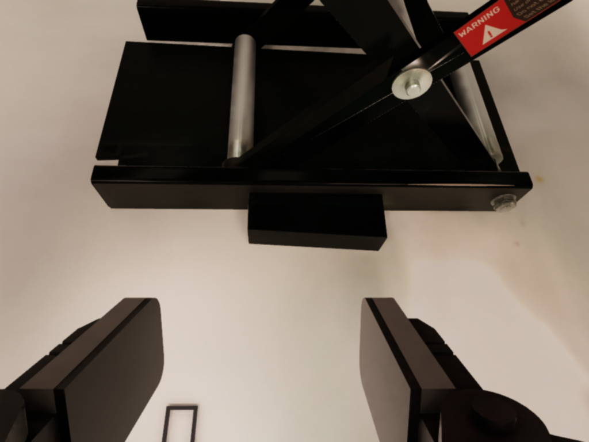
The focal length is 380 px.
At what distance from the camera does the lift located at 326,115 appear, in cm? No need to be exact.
27 centimetres or so.

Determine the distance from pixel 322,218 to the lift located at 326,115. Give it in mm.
About 84 millimetres, straight-line.

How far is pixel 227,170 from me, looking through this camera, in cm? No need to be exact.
It's 31 centimetres away.

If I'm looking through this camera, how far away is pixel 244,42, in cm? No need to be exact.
I'd say 40 centimetres.

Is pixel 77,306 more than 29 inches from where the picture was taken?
nope

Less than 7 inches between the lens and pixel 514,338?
nope

